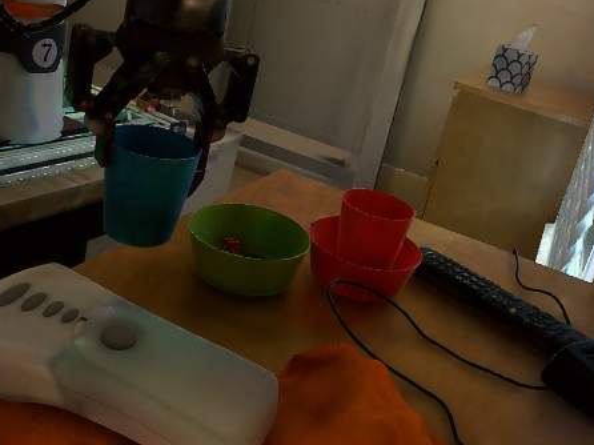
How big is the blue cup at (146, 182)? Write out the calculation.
True size ≈ 10.5 cm
Edge pixels: (129, 245), (162, 128)
Size in pixels = √((162 - 129)² + (245 - 128)²) = 122 px
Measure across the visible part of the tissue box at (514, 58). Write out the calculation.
True size ≈ 19.9 cm
Edge pixels: (504, 90), (524, 30)
Size in pixels = √((524 - 504)² + (90 - 30)²) = 63 px
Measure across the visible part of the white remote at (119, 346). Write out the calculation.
True size ≈ 4.9 cm
Edge pixels: (95, 422), (134, 303)
Size in pixels = √((134 - 95)² + (422 - 303)²) = 125 px
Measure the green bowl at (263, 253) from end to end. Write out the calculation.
True size ≈ 10.4 cm
Edge pixels: (190, 241), (303, 257)
Size in pixels = √((303 - 190)² + (257 - 241)²) = 114 px
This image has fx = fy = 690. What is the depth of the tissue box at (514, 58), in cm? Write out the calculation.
Distance = focal length × true size / size in pixels = 690 × 19.9 / 63 = 218.0 cm
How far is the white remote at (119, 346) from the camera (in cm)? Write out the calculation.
Distance = focal length × true size / size in pixels = 690 × 4.9 / 125 = 27.0 cm
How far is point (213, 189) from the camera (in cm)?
239.9
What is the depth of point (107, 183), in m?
0.543
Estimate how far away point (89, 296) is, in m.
0.292
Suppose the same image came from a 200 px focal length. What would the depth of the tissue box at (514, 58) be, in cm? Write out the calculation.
Distance = focal length × true size / size in pixels = 200 × 19.9 / 63 = 63.2 cm
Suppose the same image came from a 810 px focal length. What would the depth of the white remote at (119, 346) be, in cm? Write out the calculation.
Distance = focal length × true size / size in pixels = 810 × 4.9 / 125 = 31.8 cm
